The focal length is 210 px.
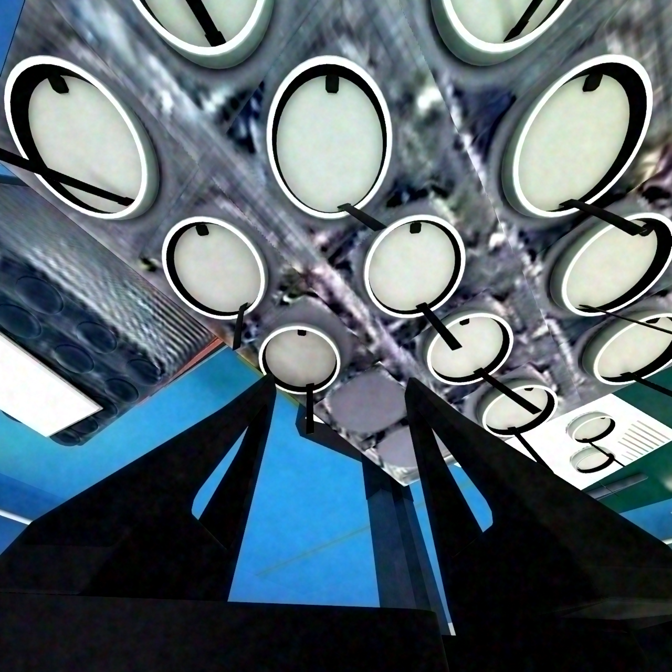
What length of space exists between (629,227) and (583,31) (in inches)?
2.75

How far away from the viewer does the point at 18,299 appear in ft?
0.905

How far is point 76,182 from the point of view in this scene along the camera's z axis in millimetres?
73

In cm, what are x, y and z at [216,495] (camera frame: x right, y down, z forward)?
(-4.5, 6.1, 8.1)

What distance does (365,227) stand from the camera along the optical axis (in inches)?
3.91

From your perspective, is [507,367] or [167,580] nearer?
[167,580]

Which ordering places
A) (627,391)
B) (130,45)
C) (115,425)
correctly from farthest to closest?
(115,425), (627,391), (130,45)

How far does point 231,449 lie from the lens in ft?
4.911

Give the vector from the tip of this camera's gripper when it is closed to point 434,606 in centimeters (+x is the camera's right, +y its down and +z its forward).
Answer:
(23.6, 62.9, 40.6)

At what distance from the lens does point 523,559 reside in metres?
0.043

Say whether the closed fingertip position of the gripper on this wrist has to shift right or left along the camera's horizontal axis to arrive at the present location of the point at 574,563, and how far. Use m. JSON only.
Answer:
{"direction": "right", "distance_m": 0.036}

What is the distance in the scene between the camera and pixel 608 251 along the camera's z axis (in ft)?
0.337

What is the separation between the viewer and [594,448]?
0.276 metres

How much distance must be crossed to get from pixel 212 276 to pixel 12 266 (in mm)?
366

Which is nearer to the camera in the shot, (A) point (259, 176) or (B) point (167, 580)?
(B) point (167, 580)

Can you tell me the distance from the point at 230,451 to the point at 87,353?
1.479m

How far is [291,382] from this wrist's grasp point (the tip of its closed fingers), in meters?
0.041

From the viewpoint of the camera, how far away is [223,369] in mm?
1194

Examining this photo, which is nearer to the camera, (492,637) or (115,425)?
(492,637)

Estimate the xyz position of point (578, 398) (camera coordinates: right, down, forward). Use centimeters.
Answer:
(16.6, 4.3, 14.7)

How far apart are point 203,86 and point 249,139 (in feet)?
0.069

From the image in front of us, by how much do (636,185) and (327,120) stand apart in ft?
0.443

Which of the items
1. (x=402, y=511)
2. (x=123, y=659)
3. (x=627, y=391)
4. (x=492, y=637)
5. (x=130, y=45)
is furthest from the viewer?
(x=402, y=511)

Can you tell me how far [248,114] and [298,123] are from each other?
0.065ft

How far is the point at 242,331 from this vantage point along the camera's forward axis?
126mm

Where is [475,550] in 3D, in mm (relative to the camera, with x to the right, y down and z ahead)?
(38, 58, 57)

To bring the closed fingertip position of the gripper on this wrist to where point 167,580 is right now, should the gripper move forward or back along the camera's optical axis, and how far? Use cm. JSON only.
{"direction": "back", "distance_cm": 6.4}
